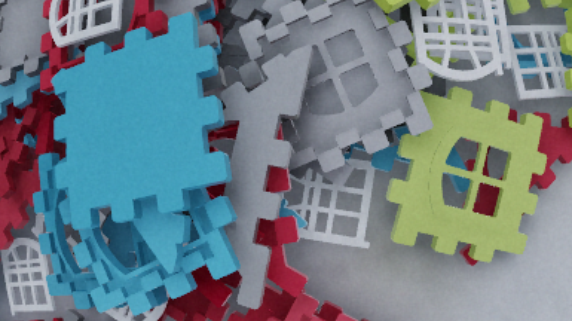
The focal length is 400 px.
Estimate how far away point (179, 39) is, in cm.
9.8
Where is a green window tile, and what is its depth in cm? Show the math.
Pixel: (422, 213)
Edge pixels: (447, 254), (483, 111)
Span in pixels = √((483 - 447)² + (254 - 111)²) = 147 px
True span ≈ 4.8 cm
Distance = focal length × true span / span in pixels = 400 × 4.8 / 147 = 13.1 cm
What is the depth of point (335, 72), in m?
0.12
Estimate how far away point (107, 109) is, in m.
0.10
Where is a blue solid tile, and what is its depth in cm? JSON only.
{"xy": [137, 119], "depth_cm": 9.6}
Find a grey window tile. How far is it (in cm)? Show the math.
Pixel: (345, 17)
Edge pixels: (307, 12), (369, 153)
Span in pixels = √((369 - 307)² + (153 - 12)²) = 154 px
True span ≈ 4.7 cm
Distance = focal length × true span / span in pixels = 400 × 4.7 / 154 = 12.2 cm
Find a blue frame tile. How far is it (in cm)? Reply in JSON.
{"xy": [140, 292], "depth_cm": 10.0}
